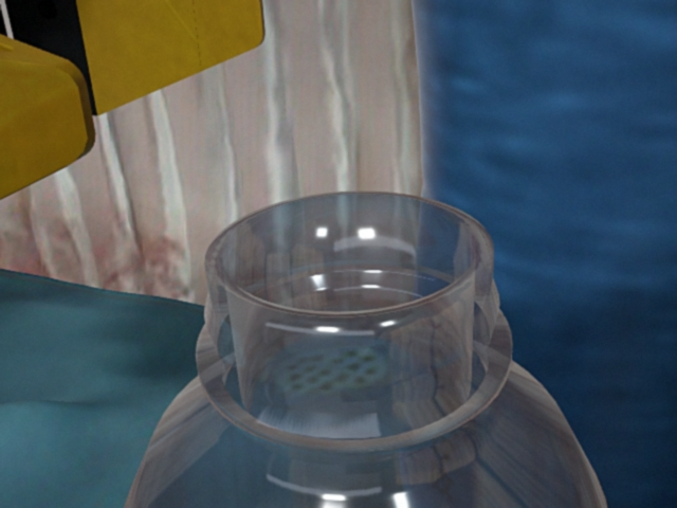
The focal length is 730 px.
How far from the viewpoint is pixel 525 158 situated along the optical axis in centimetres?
12.0

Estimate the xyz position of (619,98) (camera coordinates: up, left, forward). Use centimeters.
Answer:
(2.3, -4.1, 10.8)

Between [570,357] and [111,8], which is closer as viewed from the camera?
[570,357]

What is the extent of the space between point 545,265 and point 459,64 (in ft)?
0.12

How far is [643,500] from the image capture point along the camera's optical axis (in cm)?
13.8

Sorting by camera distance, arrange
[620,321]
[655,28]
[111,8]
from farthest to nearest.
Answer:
[111,8] → [620,321] → [655,28]

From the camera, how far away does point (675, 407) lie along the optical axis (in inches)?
5.12

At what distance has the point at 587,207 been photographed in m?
0.12

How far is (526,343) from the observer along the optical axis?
0.13 metres

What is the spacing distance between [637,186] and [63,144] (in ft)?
0.30

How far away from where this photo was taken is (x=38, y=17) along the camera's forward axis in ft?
0.72

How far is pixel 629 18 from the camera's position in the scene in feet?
0.33

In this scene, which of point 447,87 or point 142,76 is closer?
point 447,87

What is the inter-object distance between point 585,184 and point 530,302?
0.080 ft

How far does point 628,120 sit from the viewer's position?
109 millimetres

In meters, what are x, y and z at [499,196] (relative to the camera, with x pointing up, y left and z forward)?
(0.010, -0.028, 0.126)

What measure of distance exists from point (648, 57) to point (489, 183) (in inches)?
1.32

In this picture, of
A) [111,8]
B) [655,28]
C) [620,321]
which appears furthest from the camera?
[111,8]

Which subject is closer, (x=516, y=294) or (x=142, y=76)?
(x=516, y=294)

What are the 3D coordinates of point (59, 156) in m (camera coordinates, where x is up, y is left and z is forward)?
(0.016, 0.045, 0.117)

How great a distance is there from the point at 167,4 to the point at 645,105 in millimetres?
146

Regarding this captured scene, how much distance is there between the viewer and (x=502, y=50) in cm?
11.4
